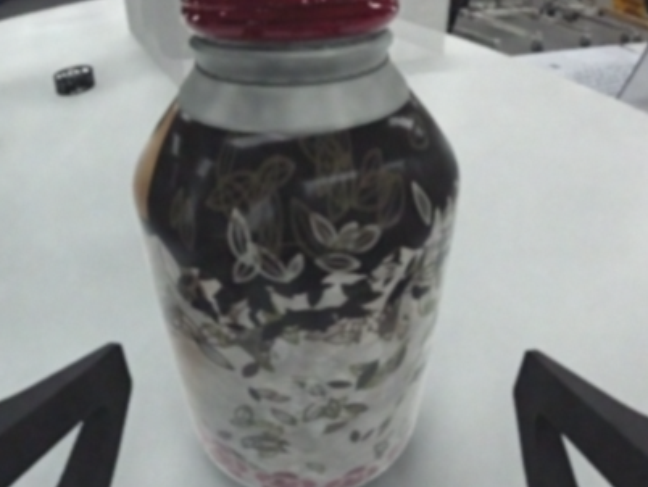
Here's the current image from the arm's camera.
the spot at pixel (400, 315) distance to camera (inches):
3.6
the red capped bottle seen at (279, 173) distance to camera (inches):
2.9
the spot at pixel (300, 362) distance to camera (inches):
3.5
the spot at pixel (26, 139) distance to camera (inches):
12.9
